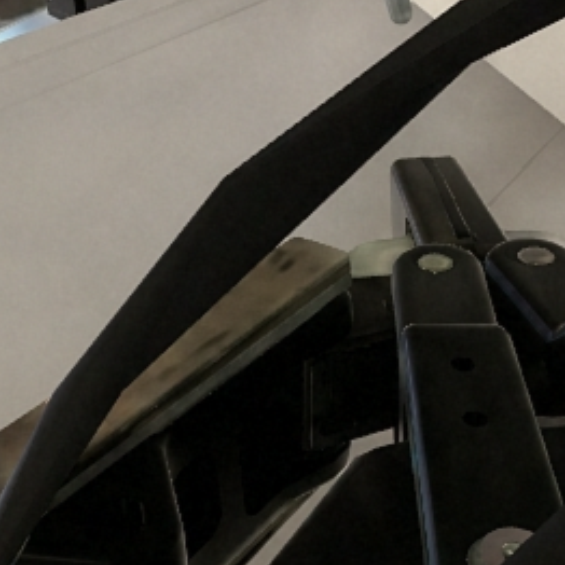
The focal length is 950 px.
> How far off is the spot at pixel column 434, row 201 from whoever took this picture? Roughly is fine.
The spot at pixel column 434, row 201 sits about 15cm away.
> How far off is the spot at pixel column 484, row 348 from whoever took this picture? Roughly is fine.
The spot at pixel column 484, row 348 sits about 10cm away.
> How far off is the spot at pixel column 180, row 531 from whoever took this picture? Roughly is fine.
The spot at pixel column 180, row 531 sits about 9cm away.
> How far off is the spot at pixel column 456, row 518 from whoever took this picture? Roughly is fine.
The spot at pixel column 456, row 518 sits about 8cm away.
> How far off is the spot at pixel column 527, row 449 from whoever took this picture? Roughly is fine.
The spot at pixel column 527, row 449 sits about 9cm away.
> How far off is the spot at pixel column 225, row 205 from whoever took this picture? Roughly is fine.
The spot at pixel column 225, row 205 sits about 6cm away.
